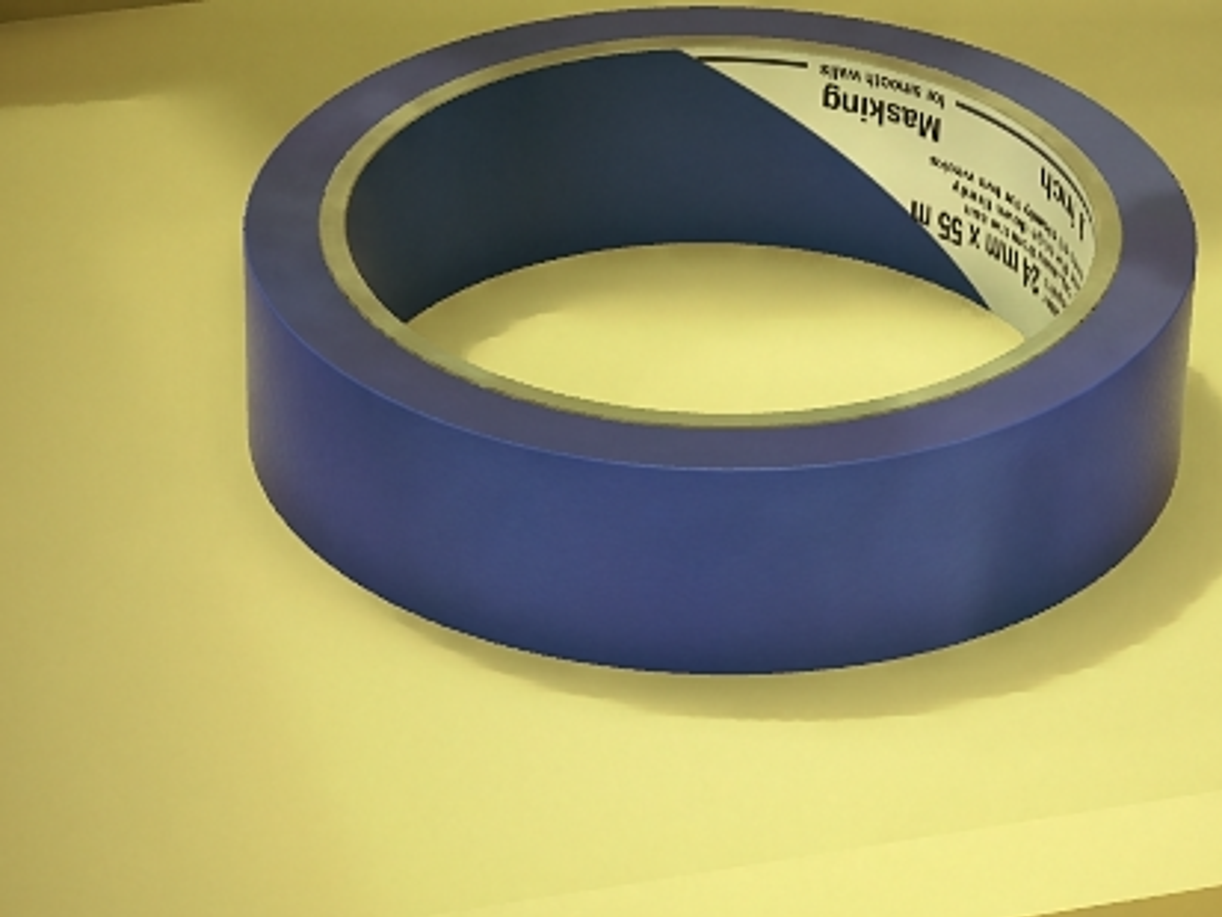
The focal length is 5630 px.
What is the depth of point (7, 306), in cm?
59.9
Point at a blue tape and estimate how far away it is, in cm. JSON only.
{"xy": [723, 87], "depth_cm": 60.6}
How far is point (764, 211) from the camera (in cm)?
61.4
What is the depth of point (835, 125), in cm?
60.7
